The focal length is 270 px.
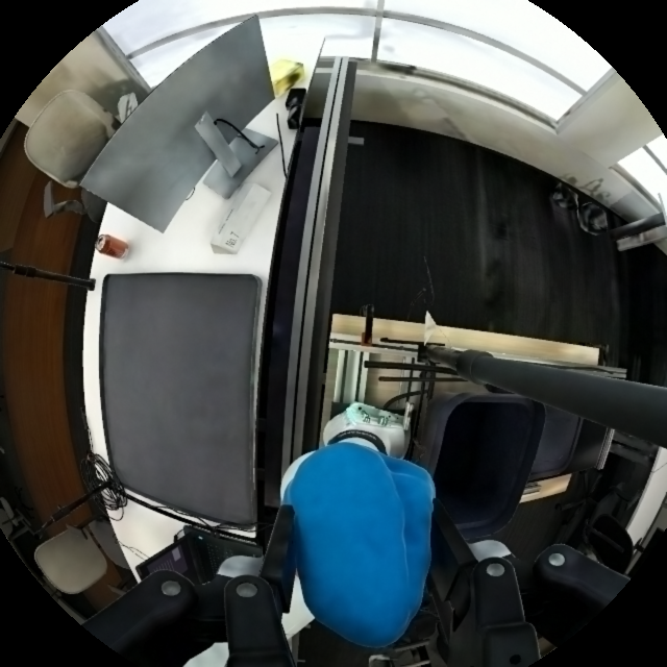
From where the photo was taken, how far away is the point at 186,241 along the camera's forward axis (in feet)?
2.259

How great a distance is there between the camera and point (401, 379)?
46.3 cm

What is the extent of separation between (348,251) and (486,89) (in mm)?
1422

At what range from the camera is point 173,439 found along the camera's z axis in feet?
2.263

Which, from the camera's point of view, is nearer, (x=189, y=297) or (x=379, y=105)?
(x=189, y=297)

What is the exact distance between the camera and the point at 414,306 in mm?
1417

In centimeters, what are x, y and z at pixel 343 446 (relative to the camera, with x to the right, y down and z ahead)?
(0.4, 4.1, 9.1)

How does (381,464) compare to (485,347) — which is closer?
(381,464)

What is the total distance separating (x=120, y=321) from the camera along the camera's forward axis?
0.690 meters

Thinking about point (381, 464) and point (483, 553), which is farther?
point (381, 464)

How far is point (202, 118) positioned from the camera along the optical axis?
1.379ft

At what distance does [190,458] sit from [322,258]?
2.559 ft

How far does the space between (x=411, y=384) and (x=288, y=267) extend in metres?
0.624

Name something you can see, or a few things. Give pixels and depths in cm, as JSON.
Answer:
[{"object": "dark grey mat", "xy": [197, 437], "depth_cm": 68.8}, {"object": "red soda can", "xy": [114, 248], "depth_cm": 61.3}, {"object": "monitor", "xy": [168, 121], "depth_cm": 35.2}, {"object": "long white block", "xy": [231, 232], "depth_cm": 66.4}]

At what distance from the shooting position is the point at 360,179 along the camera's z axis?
1417 mm

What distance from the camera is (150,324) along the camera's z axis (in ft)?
2.258

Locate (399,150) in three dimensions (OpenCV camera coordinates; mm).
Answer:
(431, -1191, 1411)

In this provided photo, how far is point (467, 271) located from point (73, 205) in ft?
7.343
